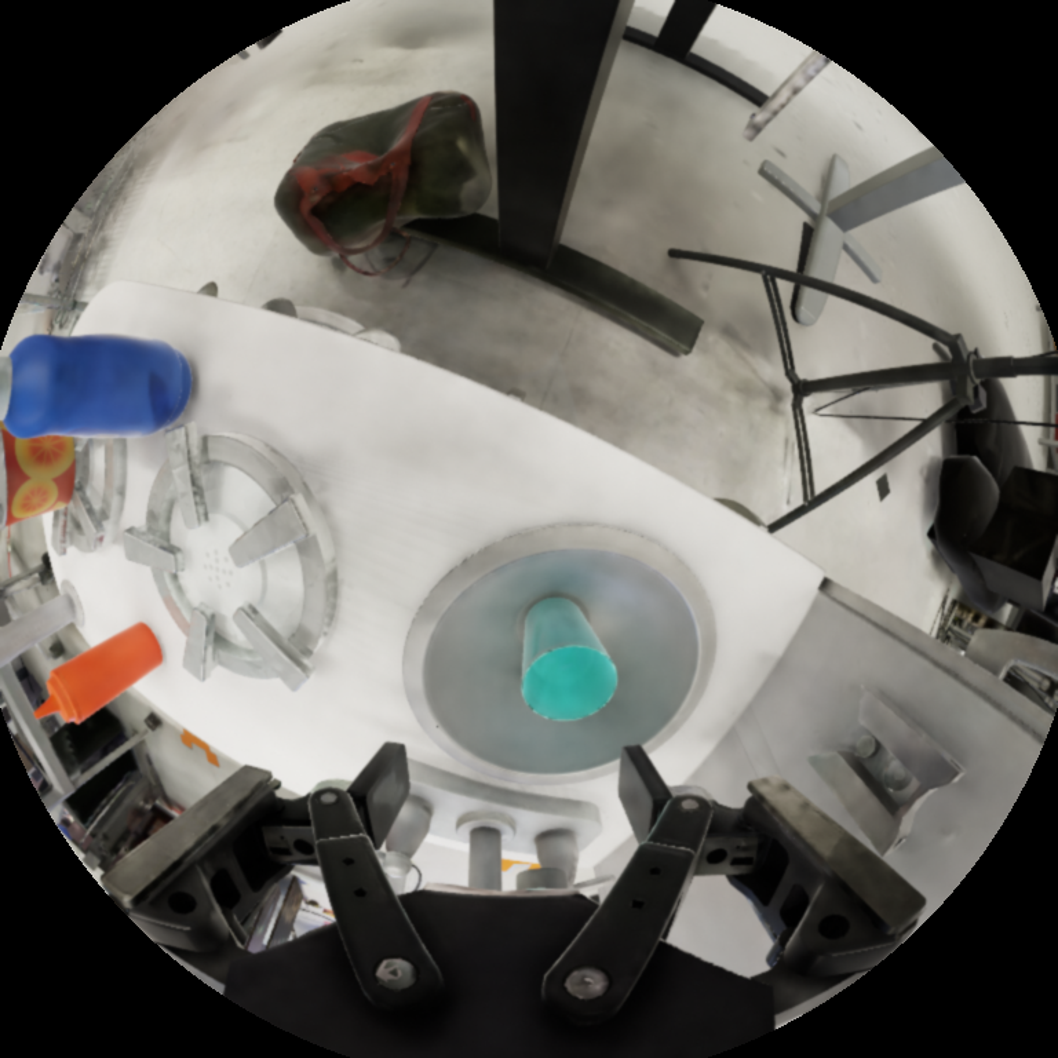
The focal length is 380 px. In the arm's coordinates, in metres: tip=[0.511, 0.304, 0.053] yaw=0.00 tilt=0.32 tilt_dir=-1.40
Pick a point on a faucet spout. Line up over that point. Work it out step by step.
Faucet spout: pixel (491, 878)
Going straight down, the gripper lands at: (508, 619)
Offset right in the picture ≈ -0.014 m
Offset up in the picture ≈ -0.108 m
Picture right, in the arm's axes = (cos(yaw), sin(yaw)) = (cos(0.00), sin(0.00)) = (1.000, 0.000)
Picture up, in the arm's axes = (-sin(yaw), cos(yaw)) = (0.000, 1.000)
Move = offset right · picture right + offset up · picture up = -0.014 · (1.000, 0.000) + (-0.108) · (0.000, 1.000) = (-0.014, -0.108) m
New position = tip + move = (0.511, 0.304) + (-0.014, -0.108) = (0.497, 0.196) m
Length of the move = √((-0.014)² + (-0.108)²) = 0.109 m
Lined up to begin with (within 0.02 m)? 0.109 ≥ 0.02, so no
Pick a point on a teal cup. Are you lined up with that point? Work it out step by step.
Teal cup: pixel (554, 660)
Going straight down, the gripper lands at: (508, 619)
Offset right in the picture ≈ 0.028 m
Offset up in the picture ≈ -0.023 m
Picture right, in the arm's axes = (cos(yaw), sin(yaw)) = (cos(0.00), sin(0.00)) = (1.000, 0.000)
Picture up, in the arm's axes = (-sin(yaw), cos(yaw)) = (0.000, 1.000)
Move = offset right · picture right + offset up · picture up = 0.028 · (1.000, 0.000) + (-0.023) · (0.000, 1.000) = (0.028, -0.023) m
New position = tip + move = (0.511, 0.304) + (0.028, -0.023) = (0.539, 0.281) m
Length of the move = √(0.028² + (-0.023)²) = 0.036 m
Lined up (within 0.02 m)? 0.036 ≥ 0.02, so no
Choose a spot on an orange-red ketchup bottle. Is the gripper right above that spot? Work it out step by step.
Orange-red ketchup bottle: pixel (130, 649)
Going straight down, the gripper lands at: (508, 619)
Offset right in the picture ≈ -0.245 m
Offset up in the picture ≈ 0.004 m
Picture right, in the arm's axes = (cos(yaw), sin(yaw)) = (cos(0.00), sin(0.00)) = (1.000, 0.000)
Picture up, in the arm's axes = (-sin(yaw), cos(yaw)) = (0.000, 1.000)
Move = offset right · picture right + offset up · picture up = -0.245 · (1.000, 0.000) + 0.004 · (0.000, 1.000) = (-0.245, 0.004) m
New position = tip + move = (0.511, 0.304) + (-0.245, 0.004) = (0.266, 0.308) m
Length of the move = √((-0.245)² + 0.004²) = 0.245 m
Lined up (within 0.02 m)? 0.245 ≥ 0.02, so no
